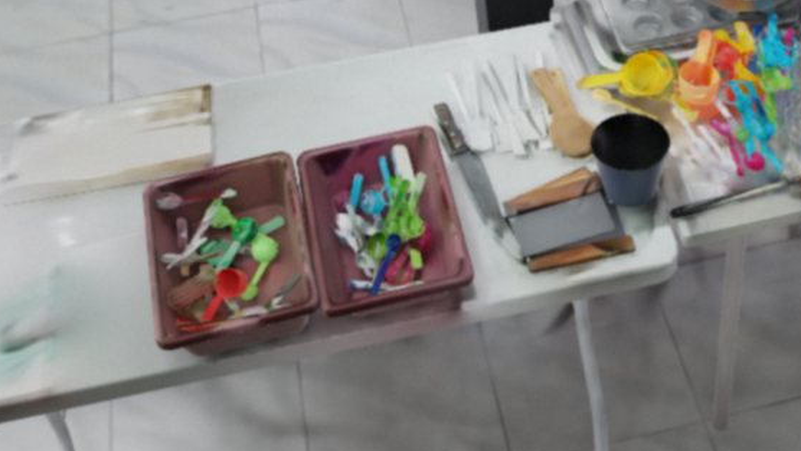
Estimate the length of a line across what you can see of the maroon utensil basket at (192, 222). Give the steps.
Actual size ≈ 23.9 cm
Edge pixels: (149, 272), (309, 239)
Size in pixels = sqrt((309 - 149)^2 + (272 - 239)^2) = 163 px
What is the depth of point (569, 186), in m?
2.021
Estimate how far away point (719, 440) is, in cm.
254.6
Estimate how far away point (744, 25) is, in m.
2.199
